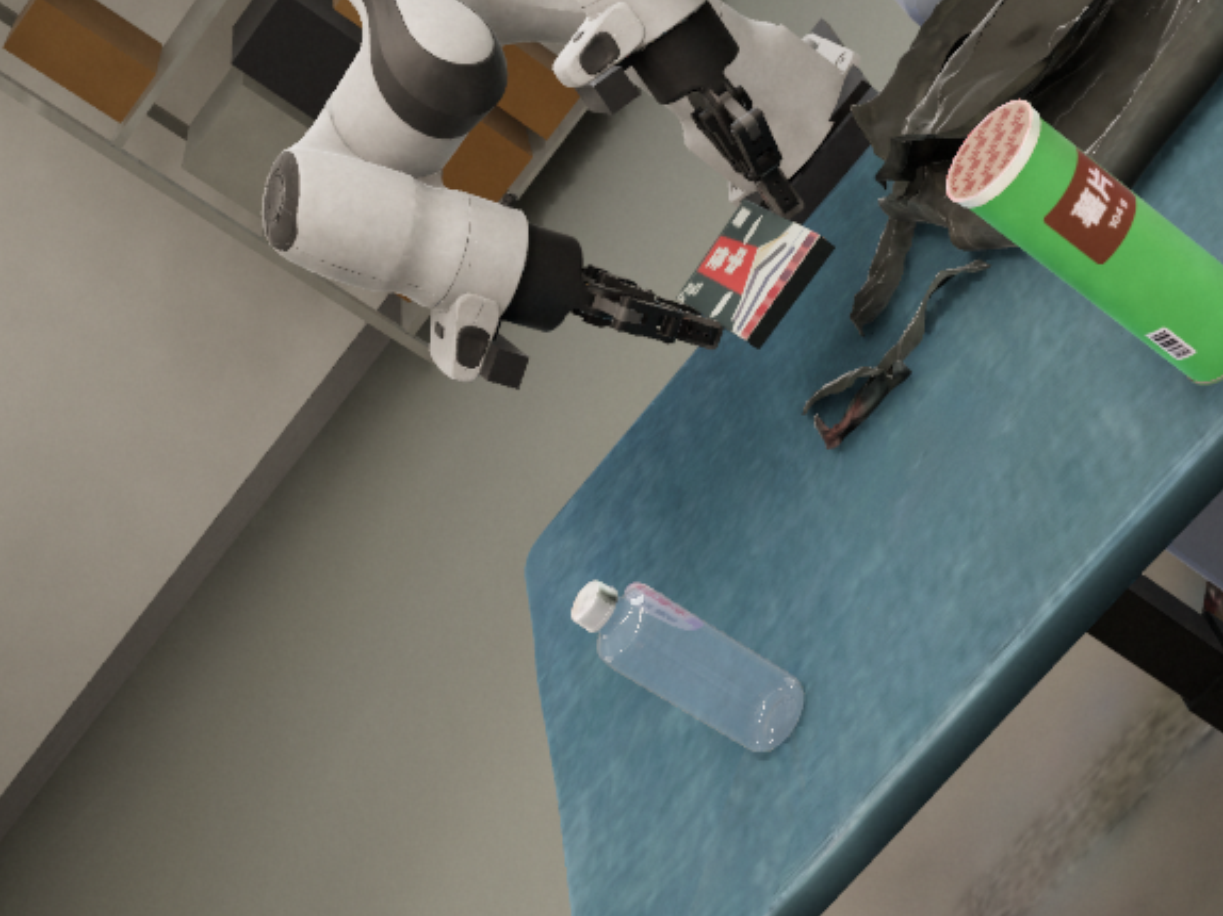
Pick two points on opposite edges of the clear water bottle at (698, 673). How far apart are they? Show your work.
Physical size ≈ 5.7 cm
Opposite edges: (679, 706), (723, 632)
Apparent size = √((723 - 679)² + (706 - 632)²) = 86 px
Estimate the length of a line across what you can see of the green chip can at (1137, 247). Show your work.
Physical size ≈ 6.5 cm
Opposite edges: (1093, 303), (1163, 215)
Apparent size = √((1163 - 1093)² + (303 - 215)²) = 112 px
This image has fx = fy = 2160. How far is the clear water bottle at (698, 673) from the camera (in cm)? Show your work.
Distance from the camera = focal length × physical size / apparent size = 2160 × 5.7 / 86 = 143.2 cm
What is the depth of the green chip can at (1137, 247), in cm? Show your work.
Distance from the camera = focal length × physical size / apparent size = 2160 × 6.5 / 112 = 125.4 cm
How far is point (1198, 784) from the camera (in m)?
2.327
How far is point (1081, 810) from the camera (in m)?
2.461
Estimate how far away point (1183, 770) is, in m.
2.359
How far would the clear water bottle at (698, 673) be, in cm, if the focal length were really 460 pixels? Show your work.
Distance from the camera = focal length × physical size / apparent size = 460 × 5.7 / 86 = 30.5 cm
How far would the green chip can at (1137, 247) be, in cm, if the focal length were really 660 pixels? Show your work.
Distance from the camera = focal length × physical size / apparent size = 660 × 6.5 / 112 = 38.3 cm
